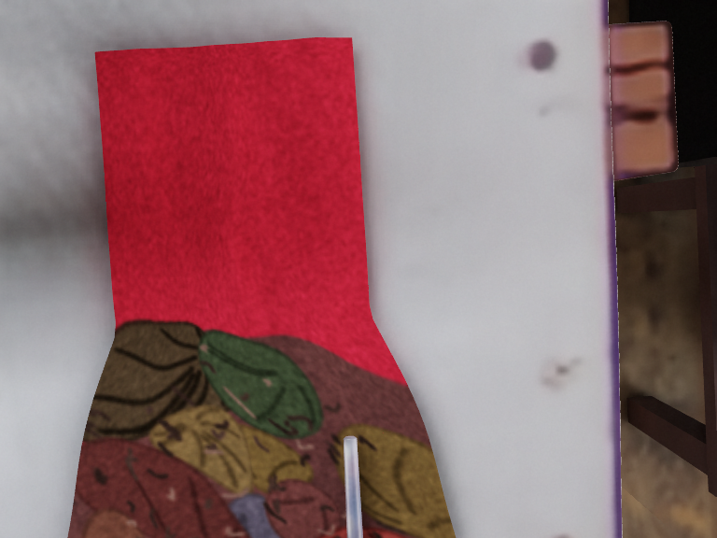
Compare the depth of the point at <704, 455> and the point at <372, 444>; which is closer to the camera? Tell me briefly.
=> The closer one is the point at <372, 444>.
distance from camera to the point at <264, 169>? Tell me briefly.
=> The point at <264, 169> sits about 18.9 cm away.
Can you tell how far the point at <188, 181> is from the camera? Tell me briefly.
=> The point at <188, 181> sits about 18.9 cm away.
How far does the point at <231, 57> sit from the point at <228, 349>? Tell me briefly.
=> It's about 6.9 cm.
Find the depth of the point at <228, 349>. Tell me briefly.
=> 18.9 cm.
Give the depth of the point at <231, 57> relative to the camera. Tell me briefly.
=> Maybe 18.6 cm.
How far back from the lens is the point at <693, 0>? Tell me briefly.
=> That's 88.9 cm.
